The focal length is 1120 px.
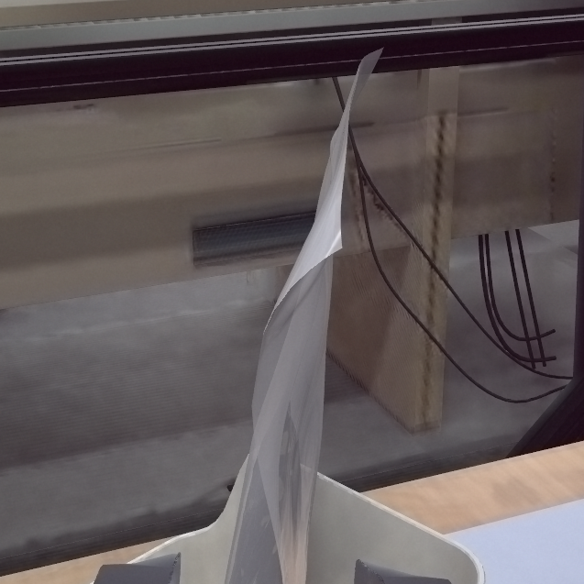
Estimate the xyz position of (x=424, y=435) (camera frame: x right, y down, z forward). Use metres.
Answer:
(0.216, 0.233, 1.837)

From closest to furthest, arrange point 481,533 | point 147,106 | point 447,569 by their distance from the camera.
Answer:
point 447,569 < point 481,533 < point 147,106

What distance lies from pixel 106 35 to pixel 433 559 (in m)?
1.129

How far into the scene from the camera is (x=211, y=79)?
1.132 metres

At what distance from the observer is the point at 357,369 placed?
199.8 cm

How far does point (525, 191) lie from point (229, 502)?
1425mm

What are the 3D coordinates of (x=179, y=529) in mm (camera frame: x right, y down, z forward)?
(-159, 335, 1593)

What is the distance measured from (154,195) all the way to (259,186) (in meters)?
0.156

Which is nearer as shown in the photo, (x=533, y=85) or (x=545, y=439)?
(x=545, y=439)

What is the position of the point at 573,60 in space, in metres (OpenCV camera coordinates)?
(0.436, -0.360, 1.736)

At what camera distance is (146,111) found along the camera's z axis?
1492mm

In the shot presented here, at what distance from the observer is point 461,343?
2.165 meters

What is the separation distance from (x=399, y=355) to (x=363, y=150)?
370mm

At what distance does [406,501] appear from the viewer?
0.589 meters

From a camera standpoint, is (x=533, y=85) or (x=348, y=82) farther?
(x=533, y=85)

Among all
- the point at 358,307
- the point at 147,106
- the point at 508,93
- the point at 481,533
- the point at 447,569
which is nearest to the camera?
the point at 447,569

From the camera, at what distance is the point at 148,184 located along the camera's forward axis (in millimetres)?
1530

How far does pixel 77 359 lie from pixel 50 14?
34.78 inches

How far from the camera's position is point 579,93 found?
176.3 centimetres

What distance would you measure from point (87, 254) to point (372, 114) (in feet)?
1.506

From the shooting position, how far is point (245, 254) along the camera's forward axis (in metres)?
1.624

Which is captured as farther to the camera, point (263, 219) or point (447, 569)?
point (263, 219)

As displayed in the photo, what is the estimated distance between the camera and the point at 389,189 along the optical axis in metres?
1.686
